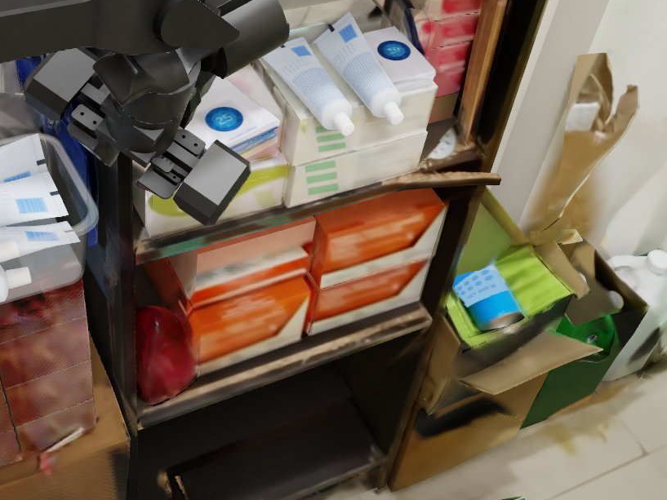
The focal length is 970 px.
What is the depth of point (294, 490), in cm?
169.8
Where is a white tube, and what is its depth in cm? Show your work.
Position in the image: (289, 59)
Edge pixels: (297, 95), (325, 70)
Apparent size = √((325 − 297)² + (95 − 70)²) = 38 px
Actual size ≈ 4.3 cm
Distance = focal length × actual size / apparent size = 970 × 4.3 / 38 = 109.8 cm
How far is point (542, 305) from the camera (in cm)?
154.6
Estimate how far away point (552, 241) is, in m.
1.656
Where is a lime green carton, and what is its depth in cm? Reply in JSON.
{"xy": [540, 294], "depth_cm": 156.0}
